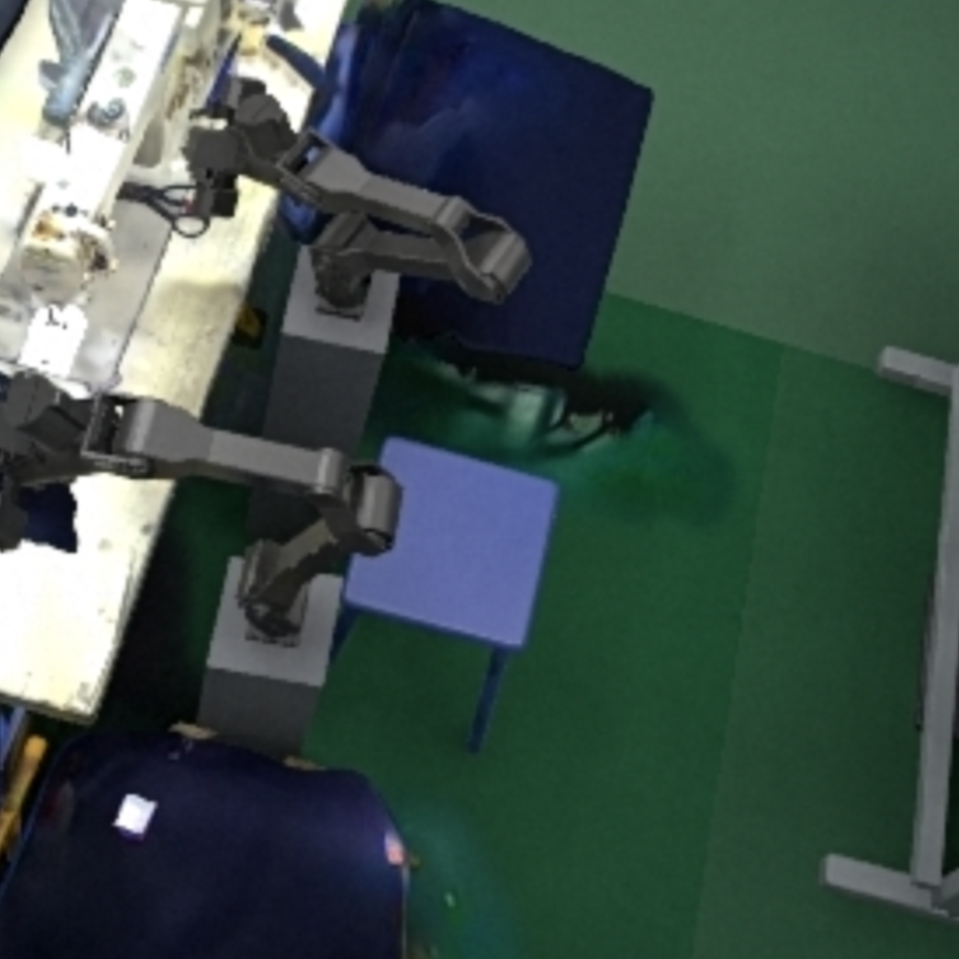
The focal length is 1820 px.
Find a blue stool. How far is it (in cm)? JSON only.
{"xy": [467, 530], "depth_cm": 260.4}
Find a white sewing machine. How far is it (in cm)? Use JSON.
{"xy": [57, 274], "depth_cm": 218.7}
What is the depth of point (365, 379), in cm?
249.1
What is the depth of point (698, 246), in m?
3.490
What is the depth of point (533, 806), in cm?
285.2
